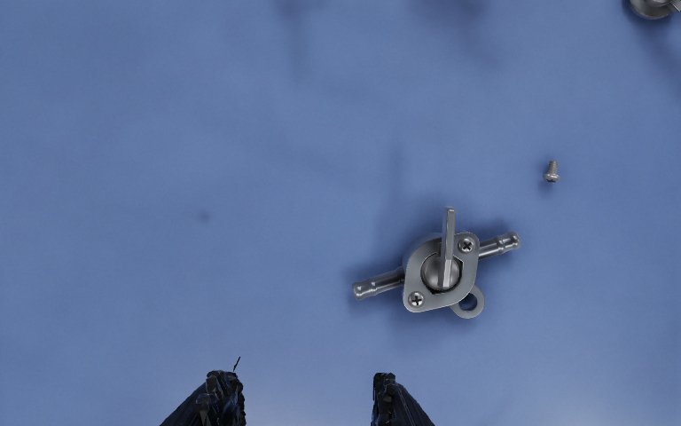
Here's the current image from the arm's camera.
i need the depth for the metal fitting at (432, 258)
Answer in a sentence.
It's about 6.9 inches away.
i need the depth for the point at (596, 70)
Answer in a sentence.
It's about 7.2 inches away.
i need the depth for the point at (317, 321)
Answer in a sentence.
It's about 7.6 inches away.
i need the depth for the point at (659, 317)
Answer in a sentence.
It's about 7.6 inches away.
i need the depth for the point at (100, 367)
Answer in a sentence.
It's about 7.6 inches away.
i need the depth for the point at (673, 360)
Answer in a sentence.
It's about 7.7 inches away.
